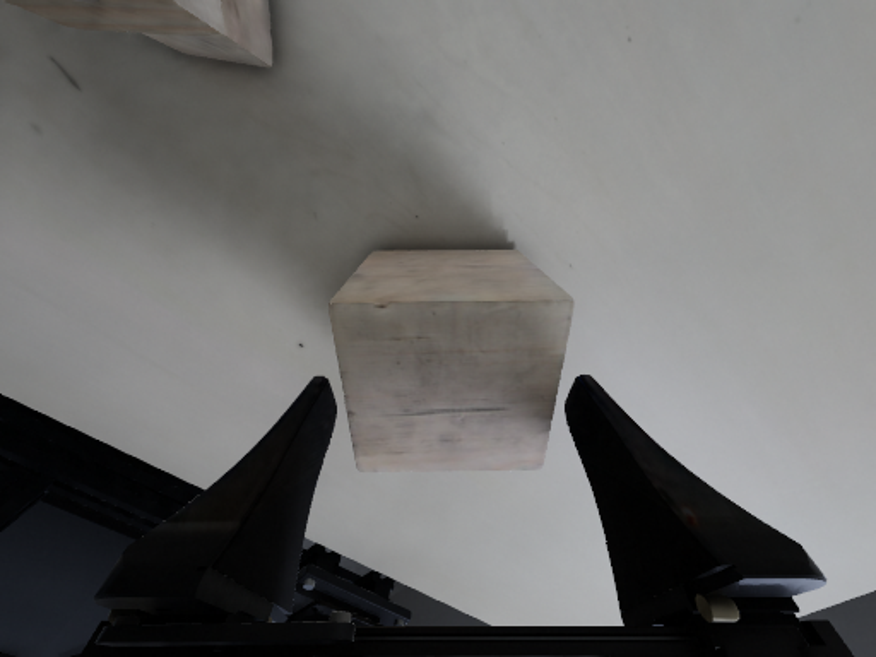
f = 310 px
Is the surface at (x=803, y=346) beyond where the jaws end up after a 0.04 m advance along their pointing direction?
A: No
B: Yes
B
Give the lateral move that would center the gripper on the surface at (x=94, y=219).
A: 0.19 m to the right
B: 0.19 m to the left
B
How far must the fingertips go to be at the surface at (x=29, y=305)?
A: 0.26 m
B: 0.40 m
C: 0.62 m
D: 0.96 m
A
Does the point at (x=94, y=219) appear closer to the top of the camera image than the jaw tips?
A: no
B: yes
B
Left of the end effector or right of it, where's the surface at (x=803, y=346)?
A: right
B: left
A
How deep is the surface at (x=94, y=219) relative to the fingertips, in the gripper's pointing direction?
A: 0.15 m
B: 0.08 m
B
